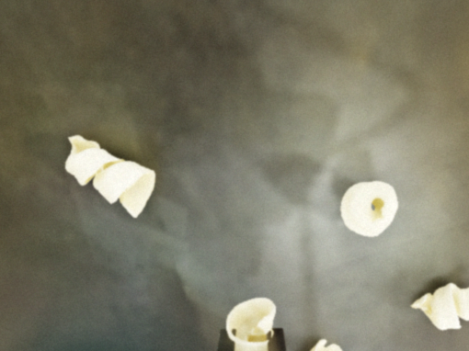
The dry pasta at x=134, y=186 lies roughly 3.5 inches from the fingertips.
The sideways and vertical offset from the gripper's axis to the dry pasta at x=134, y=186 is 2.1 inches left and 2.8 inches up.
